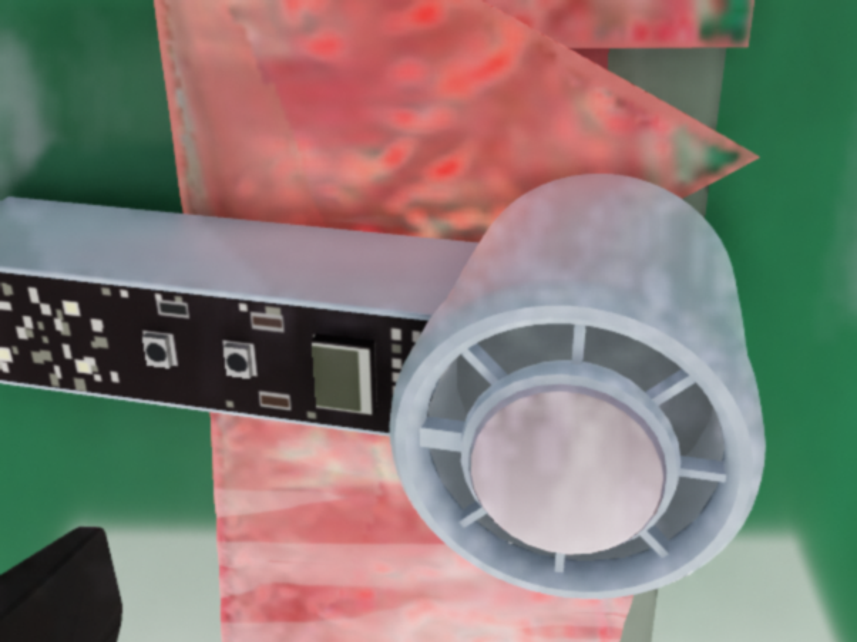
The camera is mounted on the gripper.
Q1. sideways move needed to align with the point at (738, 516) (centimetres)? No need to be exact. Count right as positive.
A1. 4

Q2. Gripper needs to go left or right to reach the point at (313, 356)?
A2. left

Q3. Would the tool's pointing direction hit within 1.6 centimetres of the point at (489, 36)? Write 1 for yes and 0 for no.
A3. 0

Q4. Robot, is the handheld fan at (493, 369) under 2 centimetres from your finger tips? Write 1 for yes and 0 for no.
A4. 0

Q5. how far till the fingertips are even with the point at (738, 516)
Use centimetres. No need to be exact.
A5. 3

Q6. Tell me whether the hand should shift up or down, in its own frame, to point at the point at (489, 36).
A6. up

